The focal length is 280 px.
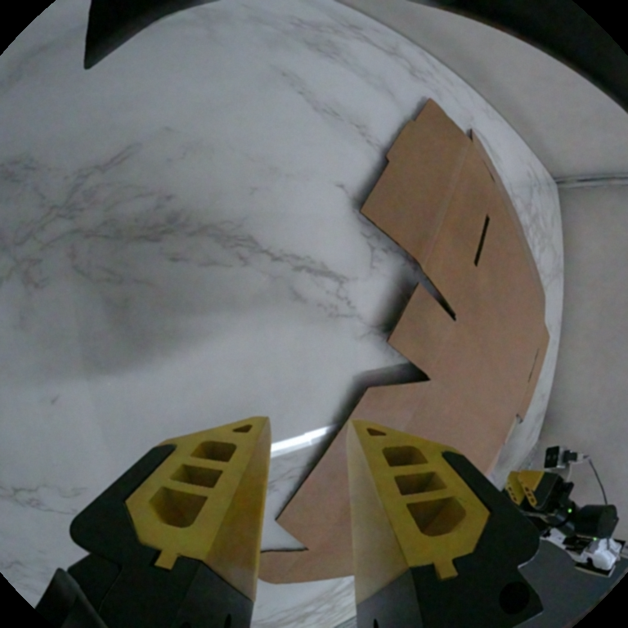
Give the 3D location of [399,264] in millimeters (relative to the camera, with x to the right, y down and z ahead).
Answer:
(55, -32, 174)

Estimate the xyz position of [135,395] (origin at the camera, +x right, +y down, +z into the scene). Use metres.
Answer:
(-0.079, 0.036, 0.103)

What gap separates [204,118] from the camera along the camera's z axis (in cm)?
10.3

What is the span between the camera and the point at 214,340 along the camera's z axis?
120 mm

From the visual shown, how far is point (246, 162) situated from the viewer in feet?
0.385

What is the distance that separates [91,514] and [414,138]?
0.778 feet

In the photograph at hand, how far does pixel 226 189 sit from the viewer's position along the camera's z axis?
0.376 ft

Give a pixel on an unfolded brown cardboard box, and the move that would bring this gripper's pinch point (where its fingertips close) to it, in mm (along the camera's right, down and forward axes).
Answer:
(492, 349), offset (172, -5, 134)

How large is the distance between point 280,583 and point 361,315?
22.8cm

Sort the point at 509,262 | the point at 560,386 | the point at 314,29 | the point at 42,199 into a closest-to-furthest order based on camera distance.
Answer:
the point at 42,199 → the point at 314,29 → the point at 509,262 → the point at 560,386

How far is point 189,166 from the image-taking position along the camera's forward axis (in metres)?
0.104

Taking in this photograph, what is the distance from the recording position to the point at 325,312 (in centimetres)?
14.9

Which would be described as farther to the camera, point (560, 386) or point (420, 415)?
point (560, 386)

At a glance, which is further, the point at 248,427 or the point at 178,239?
the point at 178,239

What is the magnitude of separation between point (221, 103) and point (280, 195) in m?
0.059

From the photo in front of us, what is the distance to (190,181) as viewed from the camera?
10.6 cm

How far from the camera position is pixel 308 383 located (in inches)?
5.83

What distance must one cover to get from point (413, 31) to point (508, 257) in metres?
0.268
